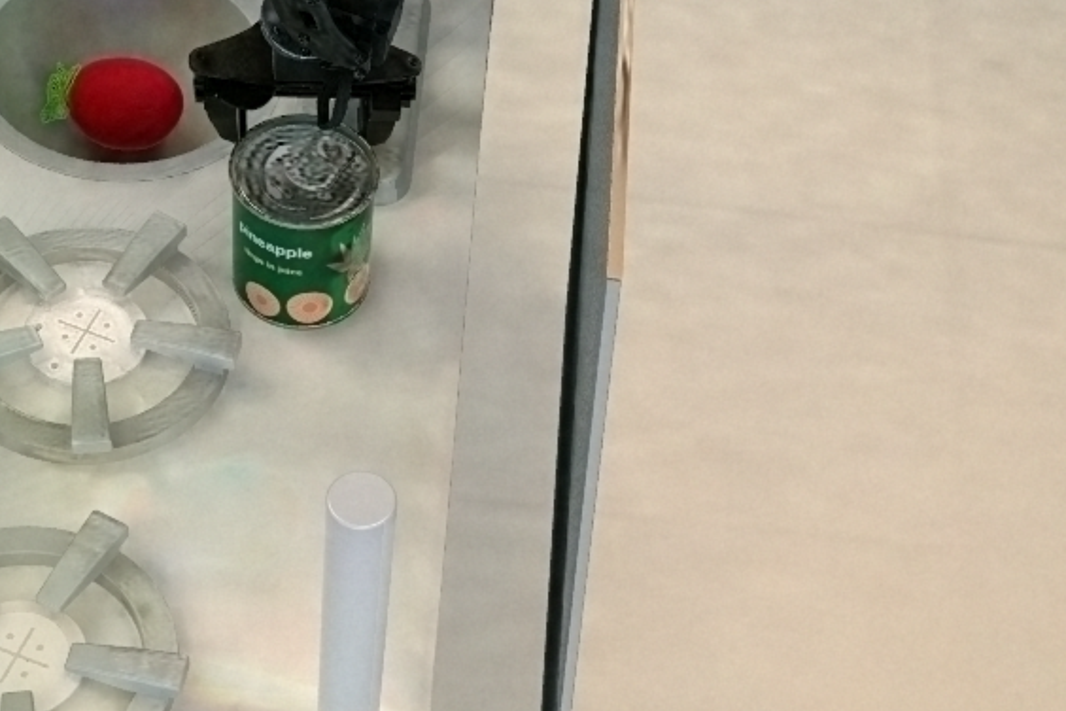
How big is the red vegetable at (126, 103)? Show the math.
Physical size ≈ 6.8 cm
Opposite edges: (47, 84), (179, 117)
Size in pixels = √((179 - 47)² + (117 - 84)²) = 136 px
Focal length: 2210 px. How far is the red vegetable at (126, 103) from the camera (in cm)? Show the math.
Depth = focal length × physical size / size in pixels = 2210 × 6.8 / 136 = 110.5 cm
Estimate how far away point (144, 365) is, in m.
1.025
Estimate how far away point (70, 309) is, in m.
1.023
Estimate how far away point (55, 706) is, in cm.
91.3
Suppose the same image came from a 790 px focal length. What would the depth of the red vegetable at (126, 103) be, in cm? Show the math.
Depth = focal length × physical size / size in pixels = 790 × 6.8 / 136 = 39.5 cm
